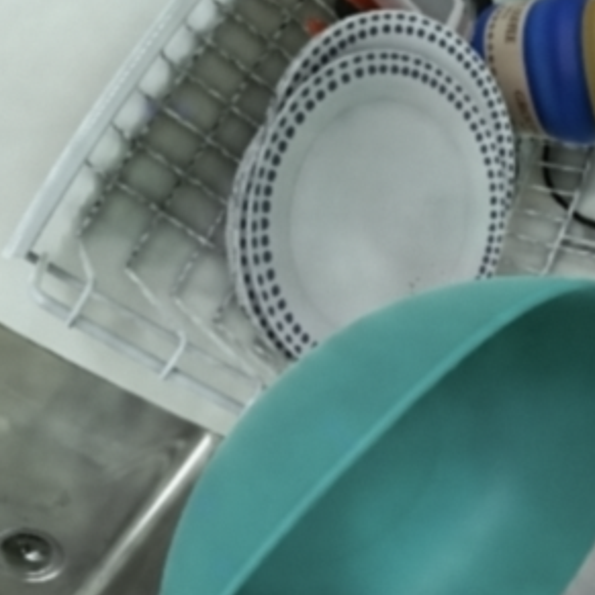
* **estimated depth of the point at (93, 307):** 34.2 centimeters
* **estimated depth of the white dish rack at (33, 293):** 15.4 centimeters
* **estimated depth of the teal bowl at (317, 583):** 16.3 centimeters
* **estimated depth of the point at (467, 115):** 36.8 centimeters
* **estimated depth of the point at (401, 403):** 6.5 centimeters
